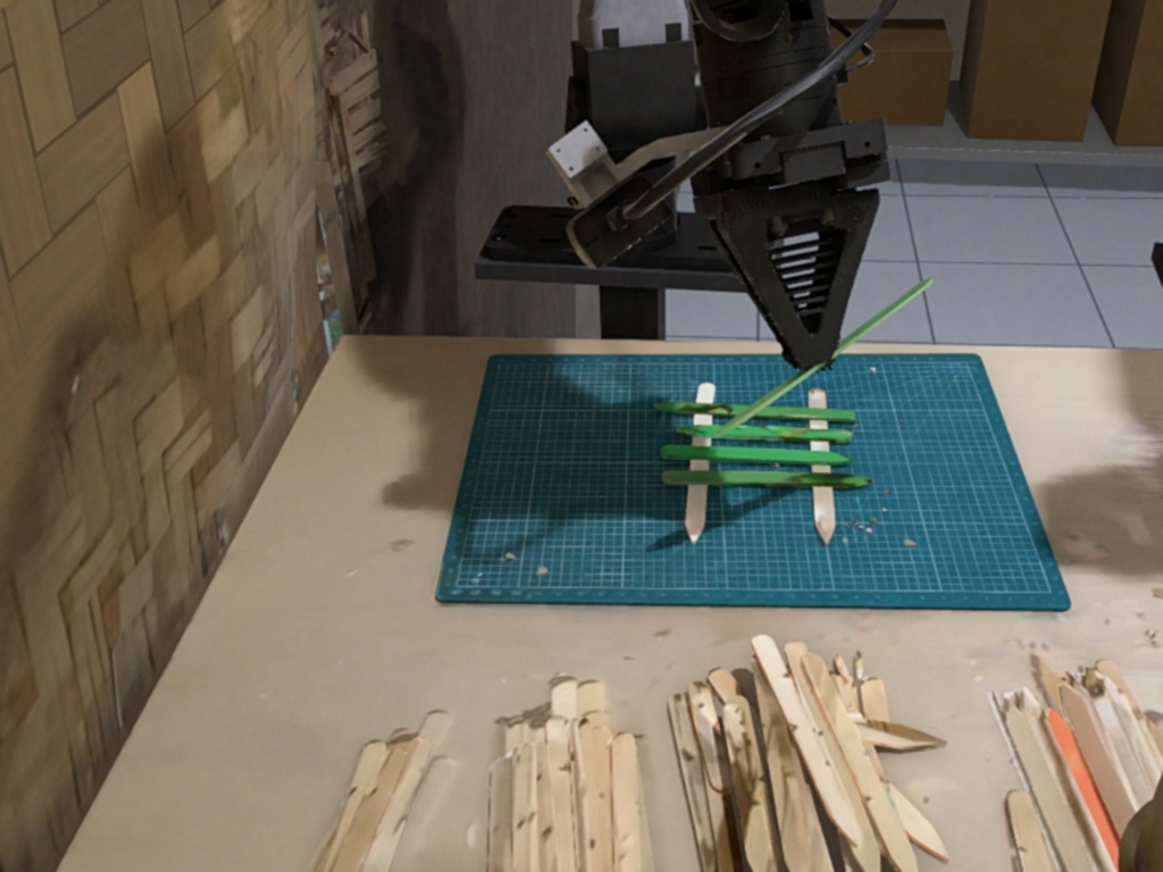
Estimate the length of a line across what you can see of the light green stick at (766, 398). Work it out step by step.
Actual span ≈ 5.6 cm
Edge pixels: (714, 436), (817, 364)
Apparent span = √((817 − 714)² + (436 − 364)²) = 126 px
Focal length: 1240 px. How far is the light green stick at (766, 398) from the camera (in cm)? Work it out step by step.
Depth = focal length × actual span ÷ apparent span = 1240 × 5.6 ÷ 126 = 55.1 cm
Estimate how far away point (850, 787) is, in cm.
47.4
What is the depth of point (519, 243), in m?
0.863
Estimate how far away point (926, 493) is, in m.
0.639
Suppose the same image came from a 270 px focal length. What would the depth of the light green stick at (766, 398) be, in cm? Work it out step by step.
Depth = focal length × actual span ÷ apparent span = 270 × 5.6 ÷ 126 = 12.0 cm
